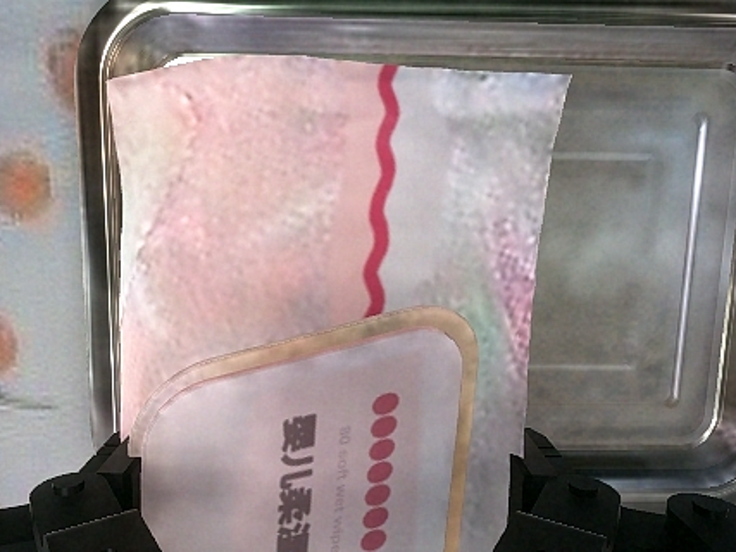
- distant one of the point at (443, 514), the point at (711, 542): the point at (443, 514)
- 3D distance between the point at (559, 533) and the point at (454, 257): 51 mm
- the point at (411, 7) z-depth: 190 mm
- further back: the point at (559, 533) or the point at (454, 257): the point at (454, 257)
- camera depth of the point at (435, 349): 110 mm
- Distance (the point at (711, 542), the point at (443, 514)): 45 mm
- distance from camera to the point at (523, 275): 117 mm
